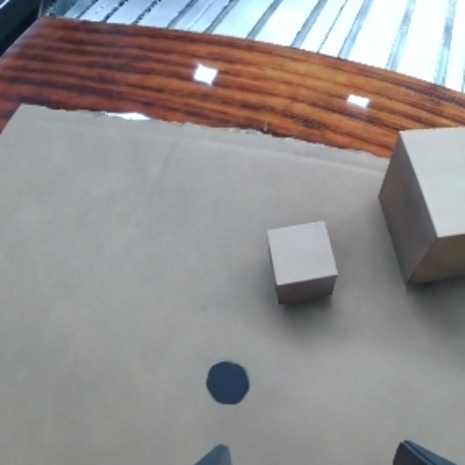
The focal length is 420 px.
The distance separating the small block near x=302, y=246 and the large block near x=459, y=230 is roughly 0.07 m.
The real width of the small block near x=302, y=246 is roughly 0.03 m.
